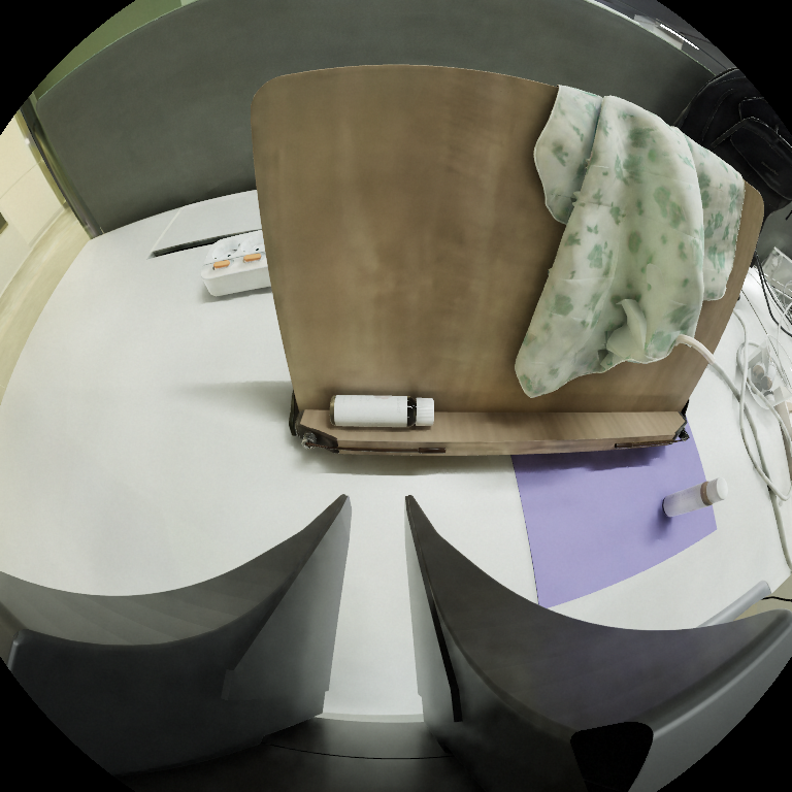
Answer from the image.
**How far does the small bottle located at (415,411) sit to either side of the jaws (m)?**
Right 0.02 m.

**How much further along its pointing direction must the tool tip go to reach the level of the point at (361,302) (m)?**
~0.13 m.

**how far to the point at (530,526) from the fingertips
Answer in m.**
~0.19 m.

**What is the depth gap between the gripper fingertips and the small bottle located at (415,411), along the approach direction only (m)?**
~0.11 m.

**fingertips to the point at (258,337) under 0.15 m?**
No.

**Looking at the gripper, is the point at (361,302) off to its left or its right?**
Left.

